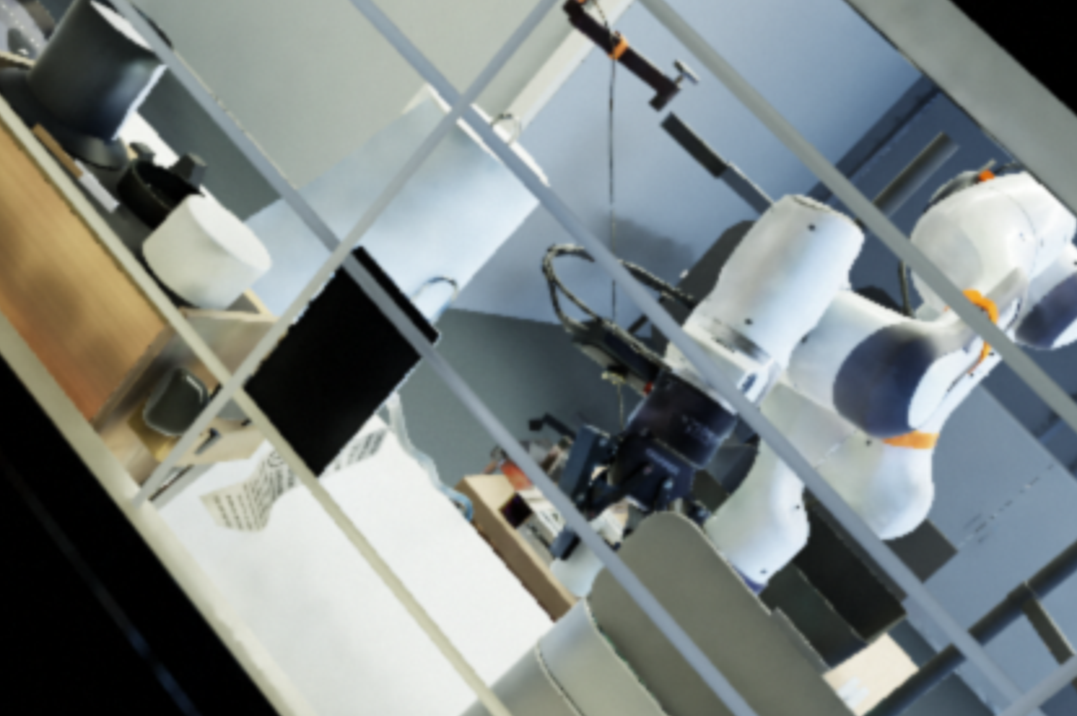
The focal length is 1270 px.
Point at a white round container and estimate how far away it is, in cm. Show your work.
Location: (203, 276)
Edge pixels: (168, 217), (243, 293)
Apparent span = √((243 - 168)² + (293 - 217)²) = 107 px
Physical span ≈ 6.3 cm
Depth = focal length × physical span / apparent span = 1270 × 6.3 / 107 = 74.8 cm
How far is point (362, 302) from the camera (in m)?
0.690
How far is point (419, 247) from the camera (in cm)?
113.7
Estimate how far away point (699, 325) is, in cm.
100.3
